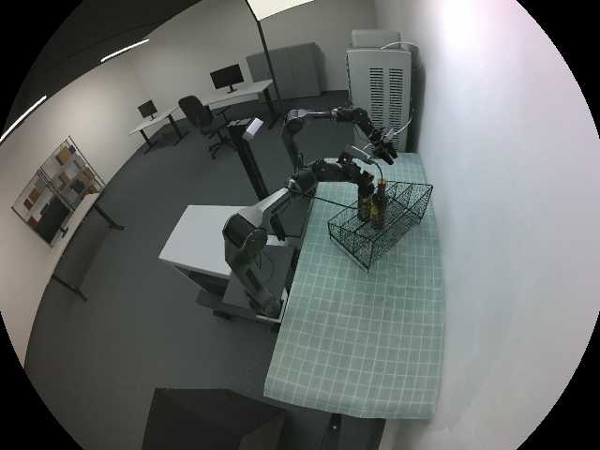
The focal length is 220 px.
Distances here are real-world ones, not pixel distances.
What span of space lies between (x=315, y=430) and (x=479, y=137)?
169.4 centimetres

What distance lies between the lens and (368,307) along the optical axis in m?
0.71

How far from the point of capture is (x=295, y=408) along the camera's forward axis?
1.04 metres

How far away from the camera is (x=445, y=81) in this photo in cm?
59.1

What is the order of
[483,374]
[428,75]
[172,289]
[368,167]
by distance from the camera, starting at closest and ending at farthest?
1. [483,374]
2. [428,75]
3. [368,167]
4. [172,289]

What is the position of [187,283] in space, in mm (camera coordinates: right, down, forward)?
(-1072, 556, 1796)

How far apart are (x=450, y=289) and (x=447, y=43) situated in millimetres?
933

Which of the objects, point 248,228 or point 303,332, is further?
point 303,332

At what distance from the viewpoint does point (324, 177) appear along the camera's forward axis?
0.56 meters

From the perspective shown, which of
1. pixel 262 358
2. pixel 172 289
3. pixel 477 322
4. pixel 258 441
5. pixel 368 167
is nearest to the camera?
pixel 477 322

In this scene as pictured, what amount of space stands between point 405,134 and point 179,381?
2.43 m

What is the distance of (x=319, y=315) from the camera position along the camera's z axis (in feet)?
2.39

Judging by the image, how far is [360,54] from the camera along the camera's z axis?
2.690 feet

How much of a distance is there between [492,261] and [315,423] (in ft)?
4.48

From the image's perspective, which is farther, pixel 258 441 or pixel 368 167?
pixel 368 167

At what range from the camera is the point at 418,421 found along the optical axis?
0.49 m

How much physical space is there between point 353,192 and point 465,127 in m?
0.64

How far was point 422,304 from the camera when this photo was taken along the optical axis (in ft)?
2.18

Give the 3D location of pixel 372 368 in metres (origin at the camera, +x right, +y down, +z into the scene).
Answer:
(0.240, 0.475, 0.572)

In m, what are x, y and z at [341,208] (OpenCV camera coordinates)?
(0.200, -0.079, 1.015)

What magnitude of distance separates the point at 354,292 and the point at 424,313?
10.99 inches

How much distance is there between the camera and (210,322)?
1.52m
